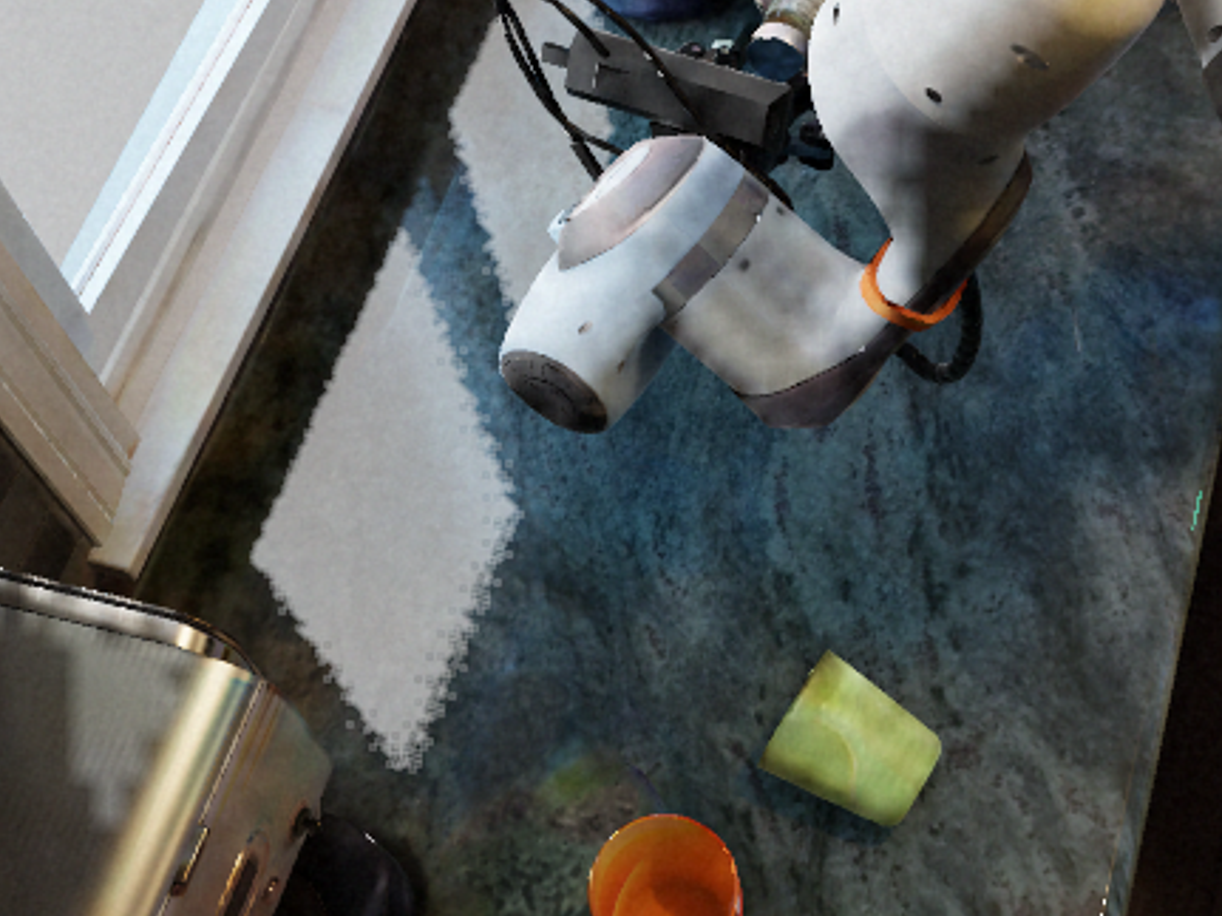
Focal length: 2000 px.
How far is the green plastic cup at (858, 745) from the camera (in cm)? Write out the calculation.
Real size ~ 8.7 cm
Opposite edges: (789, 706), (924, 783)
Size in pixels = sqrt((924 - 789)**2 + (783 - 706)**2) = 155 px
Distance from the camera = focal length * real size / size in pixels = 2000 * 8.7 / 155 = 112.3 cm
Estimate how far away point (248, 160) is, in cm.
131.8
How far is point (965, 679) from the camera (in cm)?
121.2
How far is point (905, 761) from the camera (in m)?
1.124
